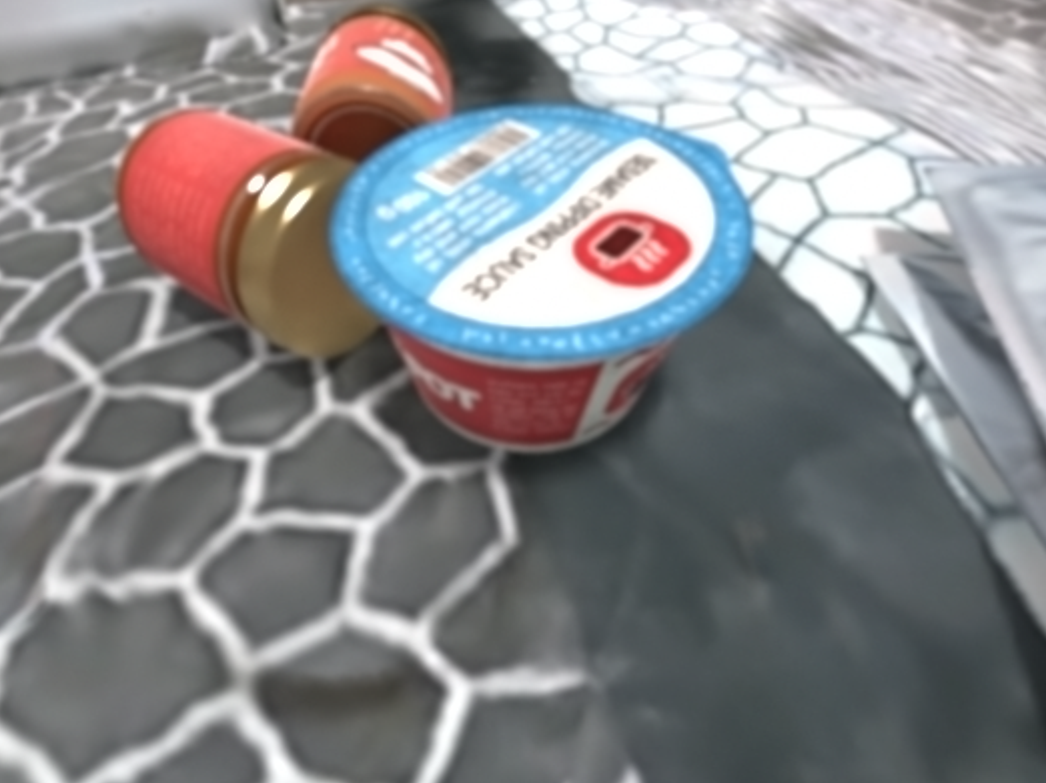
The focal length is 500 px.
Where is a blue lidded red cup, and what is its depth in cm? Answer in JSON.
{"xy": [548, 287], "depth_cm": 8.5}
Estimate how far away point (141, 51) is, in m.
0.25
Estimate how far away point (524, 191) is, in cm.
10.2
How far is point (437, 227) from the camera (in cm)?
9.7
